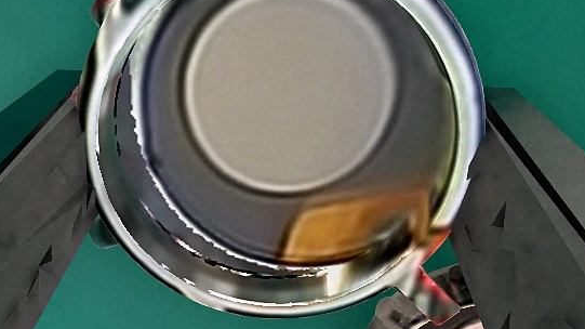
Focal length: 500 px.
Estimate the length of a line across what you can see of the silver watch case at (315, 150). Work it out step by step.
Physical span ≈ 4.5 cm
Edges: (85, 150), (475, 150)
Span in the image = 475 − 85 = 390 px
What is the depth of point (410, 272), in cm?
6.3
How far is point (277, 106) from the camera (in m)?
0.062
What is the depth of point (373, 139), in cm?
6.3
